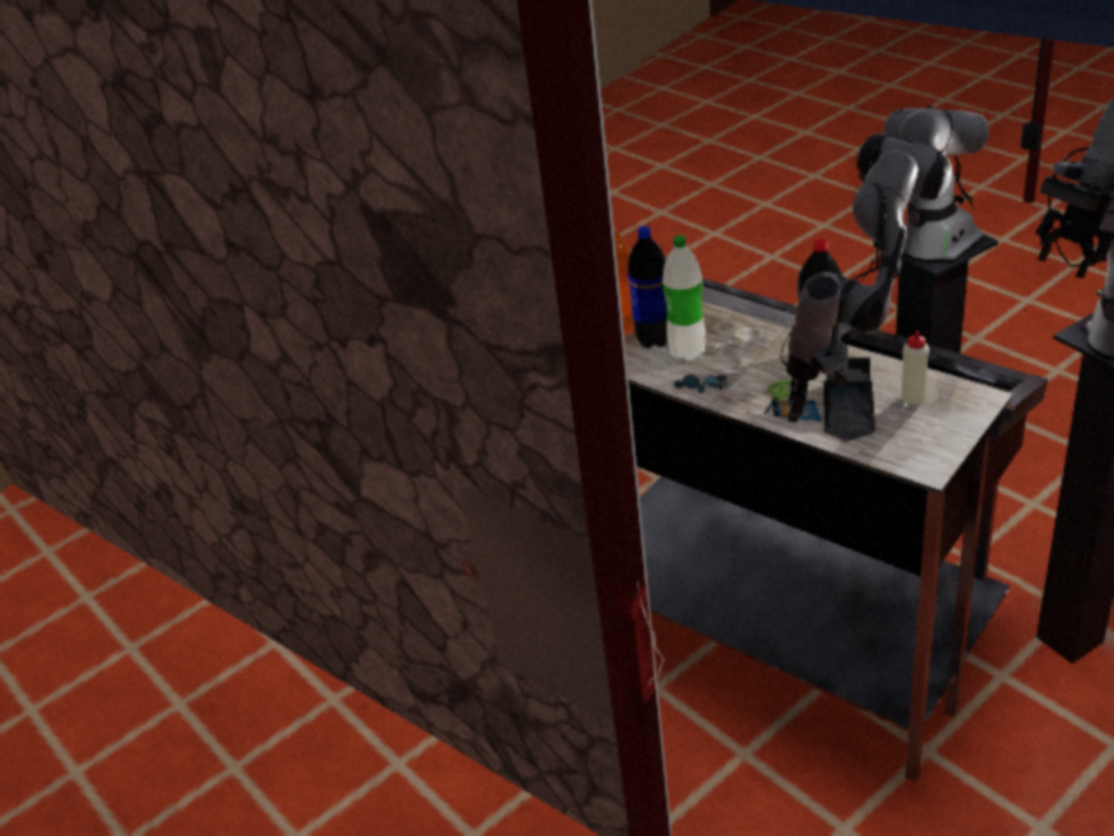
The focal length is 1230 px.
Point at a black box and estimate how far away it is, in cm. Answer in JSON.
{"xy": [845, 417], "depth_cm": 280.4}
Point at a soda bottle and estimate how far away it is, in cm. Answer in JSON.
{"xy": [684, 293], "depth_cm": 294.4}
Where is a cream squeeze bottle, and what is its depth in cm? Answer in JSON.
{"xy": [912, 394], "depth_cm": 282.3}
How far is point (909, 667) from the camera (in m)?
3.350
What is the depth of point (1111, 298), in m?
2.793
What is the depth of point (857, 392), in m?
2.809
